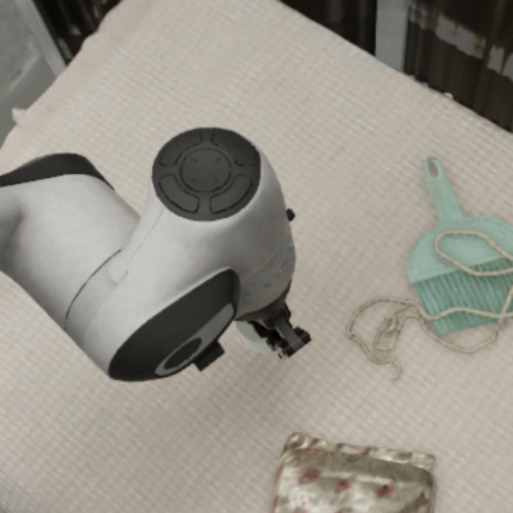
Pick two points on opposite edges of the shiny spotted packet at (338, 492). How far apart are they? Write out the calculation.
Actual size ≈ 15.3 cm
Opposite edges: (273, 482), (434, 509)
Size in the image = sqrt((434 - 273)^2 + (509 - 482)^2) = 163 px
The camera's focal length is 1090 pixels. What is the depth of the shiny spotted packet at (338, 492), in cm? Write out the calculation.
Distance = focal length * actual size / size in the image = 1090 * 15.3 / 163 = 102.3 cm
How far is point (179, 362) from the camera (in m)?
0.75
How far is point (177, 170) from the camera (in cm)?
68.7
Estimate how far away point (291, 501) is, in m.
1.04
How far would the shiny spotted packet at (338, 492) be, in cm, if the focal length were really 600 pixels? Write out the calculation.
Distance = focal length * actual size / size in the image = 600 * 15.3 / 163 = 56.3 cm
